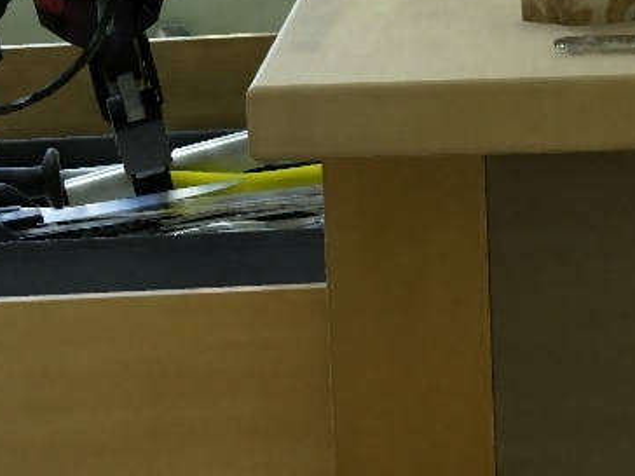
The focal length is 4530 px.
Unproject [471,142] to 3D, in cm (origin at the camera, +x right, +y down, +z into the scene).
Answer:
(5.7, -3.5, 166.6)

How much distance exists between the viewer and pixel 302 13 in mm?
1879

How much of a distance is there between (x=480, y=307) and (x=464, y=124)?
8.5cm

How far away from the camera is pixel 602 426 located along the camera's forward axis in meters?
1.74

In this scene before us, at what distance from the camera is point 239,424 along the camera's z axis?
182.2 cm

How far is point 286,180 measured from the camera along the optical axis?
2.51 metres

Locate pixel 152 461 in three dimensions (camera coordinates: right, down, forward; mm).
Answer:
(-67, 90, 1827)

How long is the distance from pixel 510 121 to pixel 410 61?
2.70 inches

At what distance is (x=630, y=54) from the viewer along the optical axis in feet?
5.62

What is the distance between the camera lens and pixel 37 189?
2.53m

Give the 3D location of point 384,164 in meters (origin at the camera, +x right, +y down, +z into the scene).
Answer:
(0.025, -0.028, 1.709)

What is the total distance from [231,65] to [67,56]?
3.70 inches

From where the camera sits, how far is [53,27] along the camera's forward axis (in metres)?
2.39

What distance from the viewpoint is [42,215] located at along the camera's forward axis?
2.42 meters

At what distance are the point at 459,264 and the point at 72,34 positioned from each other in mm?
697

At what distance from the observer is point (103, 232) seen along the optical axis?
2.38 m

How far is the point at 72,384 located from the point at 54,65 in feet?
2.56
